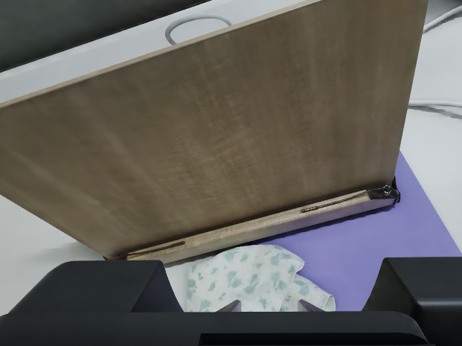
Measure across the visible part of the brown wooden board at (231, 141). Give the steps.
Real span ≈ 39.5 cm
Endpoints: (26, 210), (412, 81)
Span in the image = √((412 - 26)² + (210 - 81)²) = 407 px
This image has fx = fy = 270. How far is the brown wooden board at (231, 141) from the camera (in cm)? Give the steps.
Distance from the camera = focal length × real span / span in the image = 270 × 39.5 / 407 = 26.2 cm
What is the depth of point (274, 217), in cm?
33.6
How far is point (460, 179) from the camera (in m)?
0.358
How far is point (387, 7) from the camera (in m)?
0.185
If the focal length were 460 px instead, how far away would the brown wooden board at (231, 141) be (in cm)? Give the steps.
Distance from the camera = focal length × real span / span in the image = 460 × 39.5 / 407 = 44.6 cm
